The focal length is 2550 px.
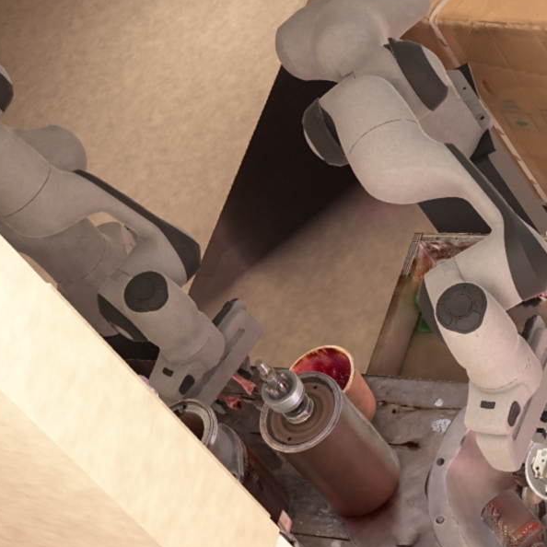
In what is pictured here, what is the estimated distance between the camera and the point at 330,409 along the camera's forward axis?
367.7cm

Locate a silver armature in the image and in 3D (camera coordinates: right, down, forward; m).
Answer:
(297, 410), at (0.035, 0.197, 3.671)

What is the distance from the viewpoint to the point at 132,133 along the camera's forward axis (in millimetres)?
5765

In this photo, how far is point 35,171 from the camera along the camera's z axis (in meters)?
3.693

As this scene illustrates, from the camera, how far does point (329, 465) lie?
3.691 m

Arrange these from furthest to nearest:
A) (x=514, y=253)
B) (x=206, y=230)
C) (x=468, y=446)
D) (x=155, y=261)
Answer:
(x=206, y=230), (x=155, y=261), (x=468, y=446), (x=514, y=253)

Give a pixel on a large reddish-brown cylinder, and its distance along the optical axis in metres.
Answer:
(368,466), 3.733 metres

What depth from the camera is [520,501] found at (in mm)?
3504

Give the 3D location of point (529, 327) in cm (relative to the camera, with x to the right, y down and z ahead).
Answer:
(33.9, 7.1, 337.6)

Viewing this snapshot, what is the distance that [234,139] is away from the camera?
5.596 meters

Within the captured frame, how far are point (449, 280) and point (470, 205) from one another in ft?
2.890

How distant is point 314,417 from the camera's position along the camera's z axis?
3679mm

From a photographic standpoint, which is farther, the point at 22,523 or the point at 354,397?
the point at 354,397

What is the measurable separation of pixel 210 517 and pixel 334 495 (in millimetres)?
885

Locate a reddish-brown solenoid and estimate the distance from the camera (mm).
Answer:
(503, 507), 3499 mm

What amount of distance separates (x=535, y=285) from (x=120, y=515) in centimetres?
77.1

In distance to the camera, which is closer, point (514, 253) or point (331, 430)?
point (514, 253)

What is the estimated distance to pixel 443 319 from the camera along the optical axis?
3.235m

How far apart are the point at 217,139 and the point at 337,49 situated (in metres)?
2.016

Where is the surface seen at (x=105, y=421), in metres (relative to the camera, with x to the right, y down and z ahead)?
(-0.180, 0.158, 2.723)
